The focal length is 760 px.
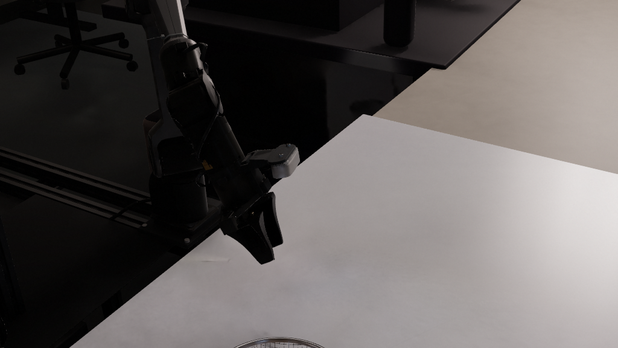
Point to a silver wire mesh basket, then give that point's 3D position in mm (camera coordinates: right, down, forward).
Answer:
(253,343), at (-73, 223, 1001)

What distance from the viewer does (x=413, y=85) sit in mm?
1913

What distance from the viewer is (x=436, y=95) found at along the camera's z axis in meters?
1.855

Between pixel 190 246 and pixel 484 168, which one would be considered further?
pixel 484 168

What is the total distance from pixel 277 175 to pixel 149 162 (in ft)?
6.279

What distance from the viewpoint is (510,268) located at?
48.62 inches

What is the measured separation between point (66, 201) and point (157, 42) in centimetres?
41.0

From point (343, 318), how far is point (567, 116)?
0.877 meters

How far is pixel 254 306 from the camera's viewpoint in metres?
1.171

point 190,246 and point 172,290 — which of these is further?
point 190,246

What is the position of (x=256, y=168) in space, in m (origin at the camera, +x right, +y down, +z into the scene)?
(-0.069, -0.008, 1.006)

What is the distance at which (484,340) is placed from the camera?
109.1 centimetres

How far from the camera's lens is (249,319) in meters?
1.144

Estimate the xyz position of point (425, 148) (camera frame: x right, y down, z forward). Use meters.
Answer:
(0.245, -0.052, 1.596)

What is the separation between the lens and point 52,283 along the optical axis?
121.8cm

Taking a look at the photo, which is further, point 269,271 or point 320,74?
point 320,74

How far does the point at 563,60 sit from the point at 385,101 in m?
0.504

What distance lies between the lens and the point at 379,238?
4.320ft
